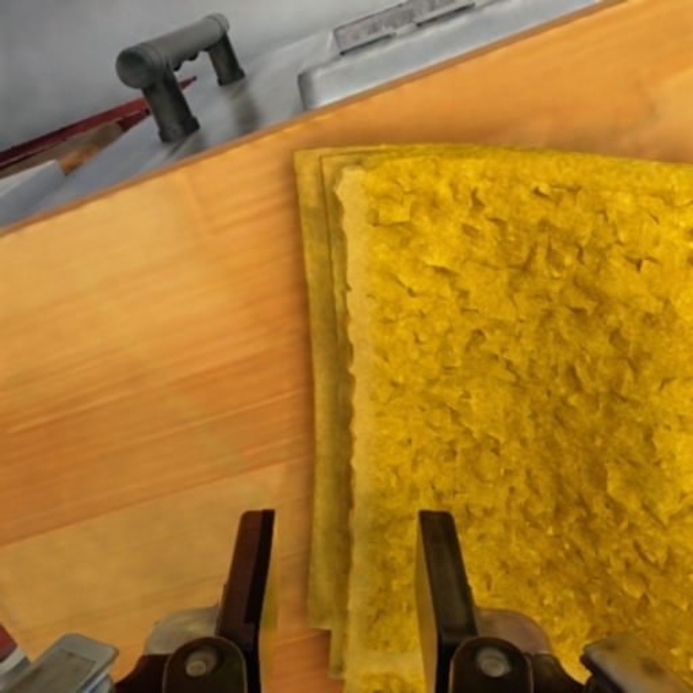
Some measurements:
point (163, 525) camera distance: 204 millimeters.
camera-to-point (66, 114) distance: 714 millimeters.
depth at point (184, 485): 198 millimeters.
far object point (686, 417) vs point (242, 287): Point (242, 287).
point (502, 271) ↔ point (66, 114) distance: 666 millimeters.
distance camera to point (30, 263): 170 millimeters.
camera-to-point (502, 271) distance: 151 millimeters.
